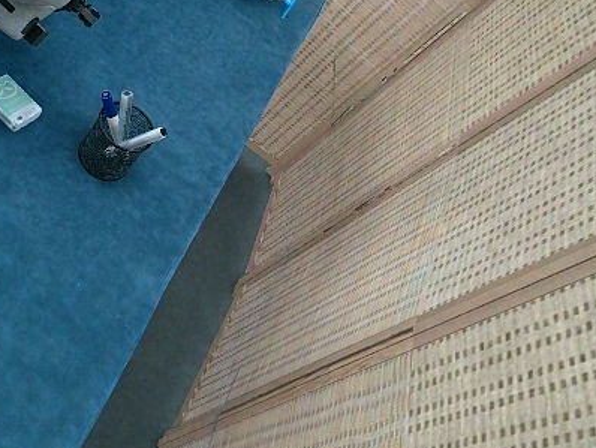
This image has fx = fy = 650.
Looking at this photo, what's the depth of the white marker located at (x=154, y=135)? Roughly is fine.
Estimated at 94 centimeters.
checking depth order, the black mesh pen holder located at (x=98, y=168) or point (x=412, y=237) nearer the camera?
The closer one is the black mesh pen holder located at (x=98, y=168).
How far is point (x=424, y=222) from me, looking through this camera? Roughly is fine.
About 127 centimeters.
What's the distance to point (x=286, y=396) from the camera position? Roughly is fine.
I'd say 125 centimeters.
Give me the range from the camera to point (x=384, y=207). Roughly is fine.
148 centimeters from the camera.
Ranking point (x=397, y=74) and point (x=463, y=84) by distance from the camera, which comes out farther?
That's point (x=397, y=74).
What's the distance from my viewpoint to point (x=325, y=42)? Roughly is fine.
That's 186 centimeters.
